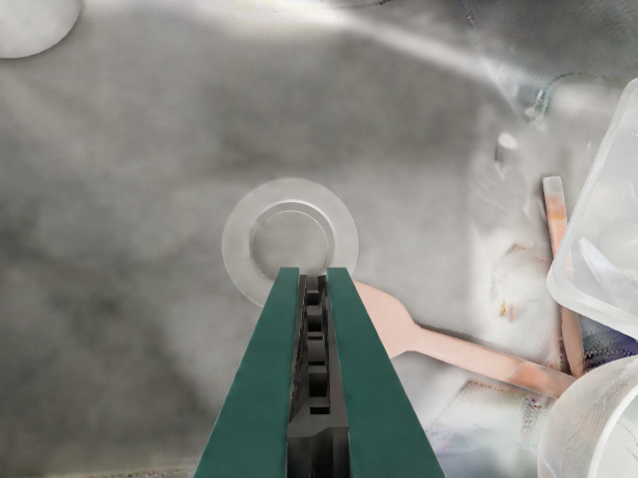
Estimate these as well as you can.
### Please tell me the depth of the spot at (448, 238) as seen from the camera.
24.3 cm

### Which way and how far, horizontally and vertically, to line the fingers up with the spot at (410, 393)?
right by 6.0 cm and down by 11.3 cm

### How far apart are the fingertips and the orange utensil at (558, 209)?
23.6 cm

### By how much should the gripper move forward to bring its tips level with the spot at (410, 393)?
12.4 cm

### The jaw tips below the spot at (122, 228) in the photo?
yes

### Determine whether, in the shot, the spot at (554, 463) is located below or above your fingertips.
below

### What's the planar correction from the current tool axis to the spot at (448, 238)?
right by 9.0 cm and down by 2.5 cm

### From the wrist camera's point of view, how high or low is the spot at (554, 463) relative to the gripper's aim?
down by 11.0 cm

